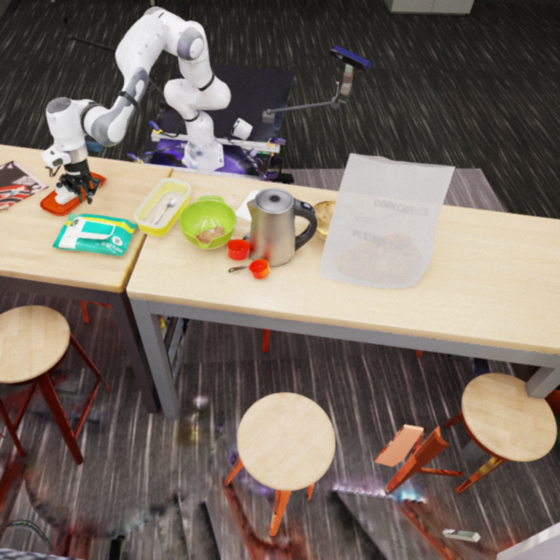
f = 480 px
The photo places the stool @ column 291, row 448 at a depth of 1.52 m.
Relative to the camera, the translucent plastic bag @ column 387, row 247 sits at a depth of 1.45 m.
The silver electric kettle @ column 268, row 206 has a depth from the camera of 1.44 m.
